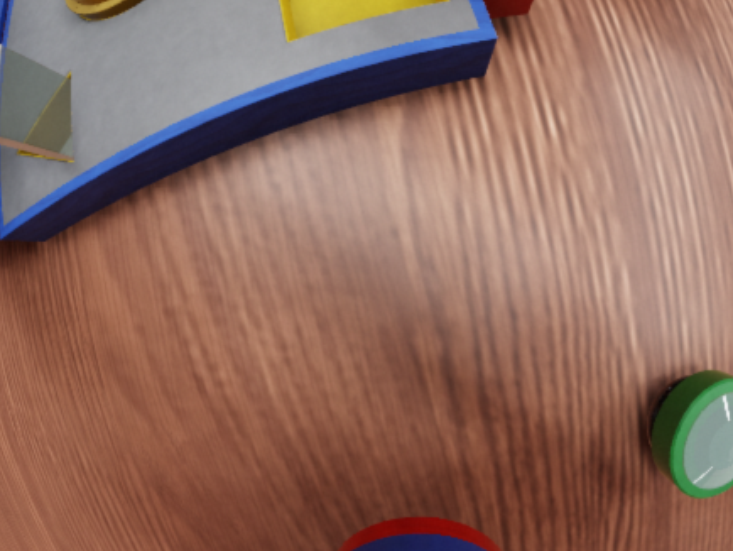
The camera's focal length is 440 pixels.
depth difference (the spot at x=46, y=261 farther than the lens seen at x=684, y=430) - 56 millimeters
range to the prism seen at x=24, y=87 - 97 millimeters
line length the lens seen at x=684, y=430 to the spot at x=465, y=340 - 73 millimeters
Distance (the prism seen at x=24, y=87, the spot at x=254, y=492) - 156 millimeters
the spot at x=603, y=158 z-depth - 124 millimeters
